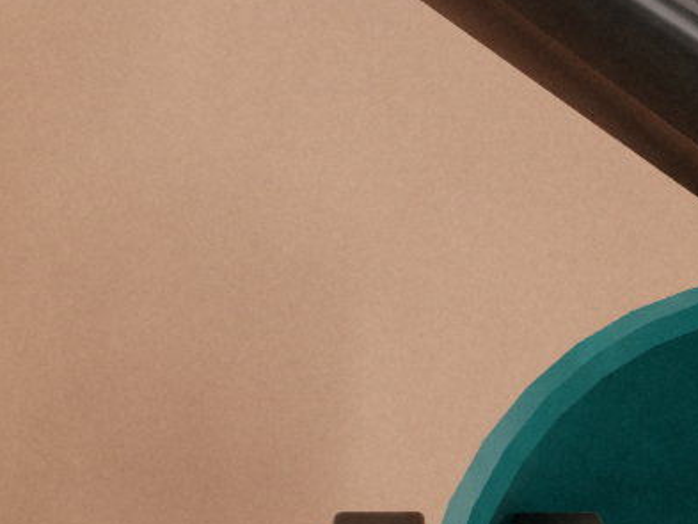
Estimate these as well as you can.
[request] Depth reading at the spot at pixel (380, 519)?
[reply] 11.9 cm.
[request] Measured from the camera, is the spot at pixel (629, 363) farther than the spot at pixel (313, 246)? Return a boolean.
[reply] False
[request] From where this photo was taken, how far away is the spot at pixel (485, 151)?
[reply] 40.8 cm.
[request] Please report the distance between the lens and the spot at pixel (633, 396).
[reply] 12.4 cm.
